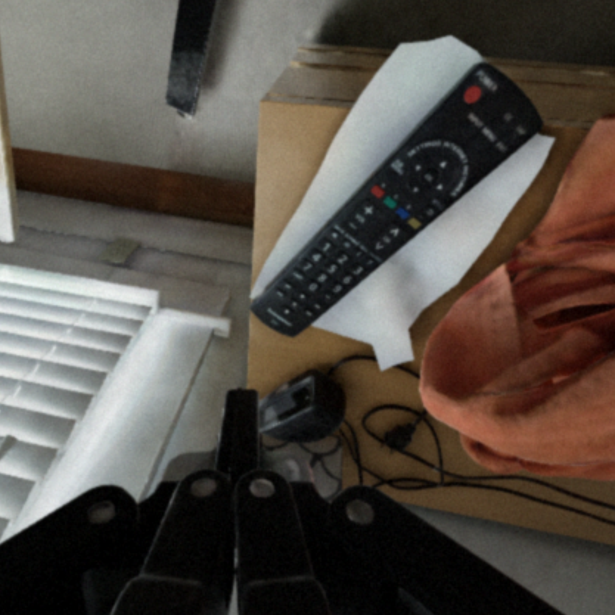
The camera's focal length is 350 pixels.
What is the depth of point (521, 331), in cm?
19.8
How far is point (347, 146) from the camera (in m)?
0.219
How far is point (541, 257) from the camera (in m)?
0.207
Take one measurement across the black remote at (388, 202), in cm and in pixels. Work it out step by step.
True span ≈ 4.9 cm
Endpoints: (365, 179), (418, 233)
Span in the image = √((418 - 365)² + (233 - 179)²) = 76 px
